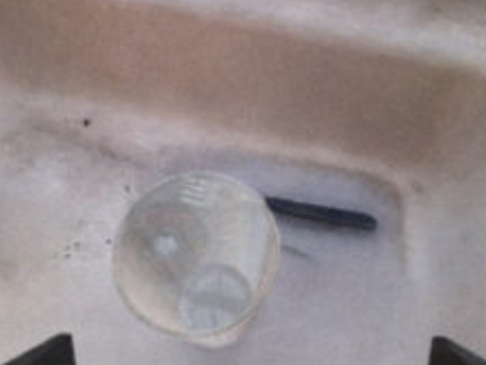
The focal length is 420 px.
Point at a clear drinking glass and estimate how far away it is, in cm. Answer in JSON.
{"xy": [189, 229], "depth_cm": 23.5}
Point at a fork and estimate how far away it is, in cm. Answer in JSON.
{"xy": [315, 214], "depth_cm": 31.8}
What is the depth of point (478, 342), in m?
0.247
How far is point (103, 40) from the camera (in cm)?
34.0
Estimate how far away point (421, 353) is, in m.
0.276
